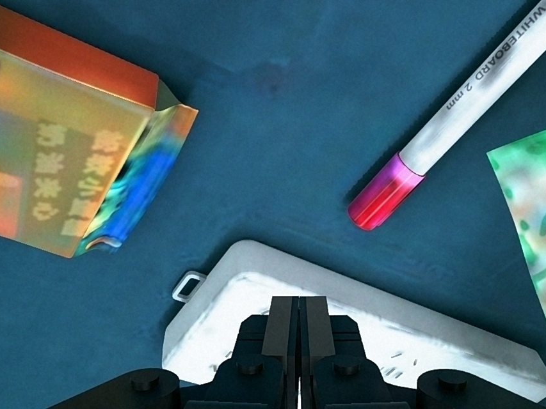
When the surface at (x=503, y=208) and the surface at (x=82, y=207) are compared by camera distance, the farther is the surface at (x=503, y=208).
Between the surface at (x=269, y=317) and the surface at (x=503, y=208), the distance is 20.9cm.
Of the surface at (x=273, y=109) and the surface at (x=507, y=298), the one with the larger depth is the surface at (x=507, y=298).
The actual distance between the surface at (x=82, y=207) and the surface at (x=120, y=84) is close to 5.6cm.
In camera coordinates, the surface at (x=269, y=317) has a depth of 14.1cm.
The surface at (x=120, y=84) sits 23.0cm from the camera.
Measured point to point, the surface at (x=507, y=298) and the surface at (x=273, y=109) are 19.1cm apart.
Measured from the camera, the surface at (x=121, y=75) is 23.5cm away.
